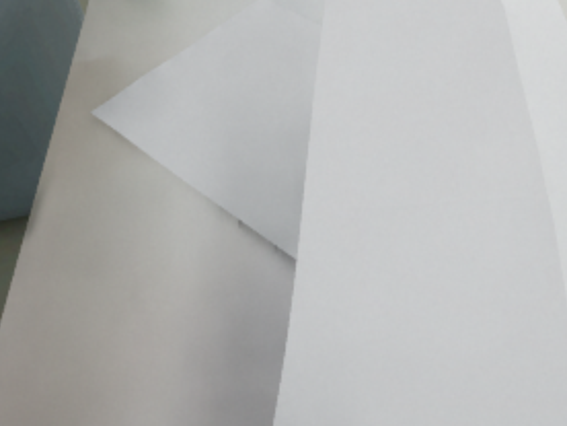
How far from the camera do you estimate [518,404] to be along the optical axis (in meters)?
0.096

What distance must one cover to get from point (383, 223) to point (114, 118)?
0.438m

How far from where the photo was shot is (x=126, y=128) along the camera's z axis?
0.509 meters

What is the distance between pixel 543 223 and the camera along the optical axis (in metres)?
0.109

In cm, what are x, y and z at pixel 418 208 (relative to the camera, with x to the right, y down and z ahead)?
(2.9, -0.1, 11.8)

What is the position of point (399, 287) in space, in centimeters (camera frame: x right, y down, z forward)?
(2.4, 1.4, 11.1)

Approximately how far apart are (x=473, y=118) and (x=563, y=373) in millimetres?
59

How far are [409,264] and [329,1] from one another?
0.315 feet

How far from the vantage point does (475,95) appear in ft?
0.435

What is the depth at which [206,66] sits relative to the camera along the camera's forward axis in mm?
542

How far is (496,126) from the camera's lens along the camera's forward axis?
0.409 ft

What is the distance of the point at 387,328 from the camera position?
108 mm

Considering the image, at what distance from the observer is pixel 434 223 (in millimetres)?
115

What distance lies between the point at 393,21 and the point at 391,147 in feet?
0.167

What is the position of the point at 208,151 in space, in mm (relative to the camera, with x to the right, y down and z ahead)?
(-55, -54, 484)

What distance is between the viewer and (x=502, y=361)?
99 millimetres
